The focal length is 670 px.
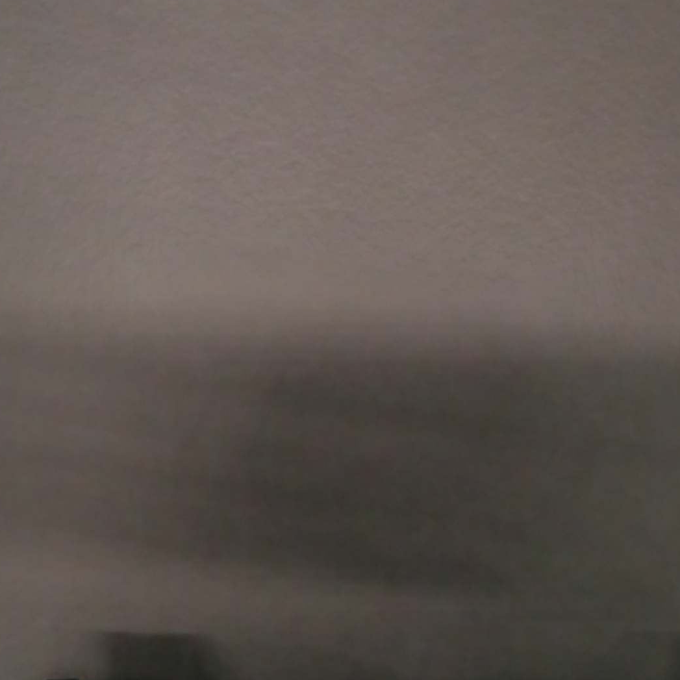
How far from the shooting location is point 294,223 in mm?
98

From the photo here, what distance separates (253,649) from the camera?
0.333ft

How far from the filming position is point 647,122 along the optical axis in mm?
97

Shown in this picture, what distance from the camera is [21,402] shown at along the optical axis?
10.0 cm

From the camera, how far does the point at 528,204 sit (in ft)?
0.32

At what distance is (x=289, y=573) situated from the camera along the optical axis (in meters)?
0.10

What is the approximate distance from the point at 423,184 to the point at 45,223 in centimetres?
5.6

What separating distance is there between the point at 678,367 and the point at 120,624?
92mm

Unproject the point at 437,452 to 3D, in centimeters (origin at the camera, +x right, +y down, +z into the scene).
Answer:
(1.5, 1.7, 10.0)

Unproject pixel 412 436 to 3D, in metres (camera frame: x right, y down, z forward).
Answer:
(0.011, 0.014, 0.100)

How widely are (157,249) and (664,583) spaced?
0.297ft

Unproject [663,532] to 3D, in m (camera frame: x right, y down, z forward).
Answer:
(0.048, 0.029, 0.100)

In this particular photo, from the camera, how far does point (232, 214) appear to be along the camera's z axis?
0.10 metres

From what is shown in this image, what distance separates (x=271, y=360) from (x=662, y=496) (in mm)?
62

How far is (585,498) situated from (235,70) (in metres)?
0.08

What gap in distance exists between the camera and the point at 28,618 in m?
0.10

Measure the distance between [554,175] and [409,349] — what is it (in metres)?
0.03

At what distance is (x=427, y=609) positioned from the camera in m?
0.10
